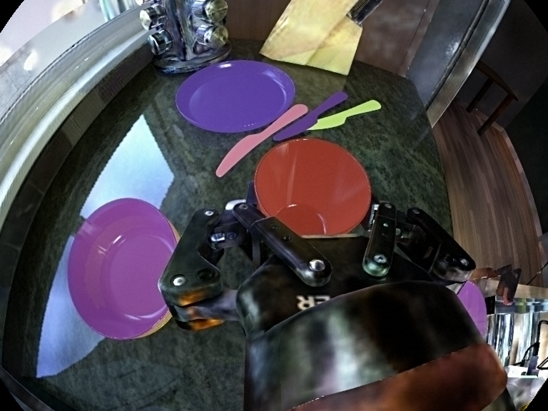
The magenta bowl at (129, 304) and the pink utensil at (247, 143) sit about 22.9 centimeters from each other.
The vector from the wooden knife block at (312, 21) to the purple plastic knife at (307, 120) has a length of 19.9 centimeters.
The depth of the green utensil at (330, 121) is 30.8 centimeters.
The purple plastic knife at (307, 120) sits 30.0 centimeters from the camera.
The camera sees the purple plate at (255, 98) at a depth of 32.2 centimeters.
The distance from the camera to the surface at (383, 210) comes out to 11.8 centimeters.
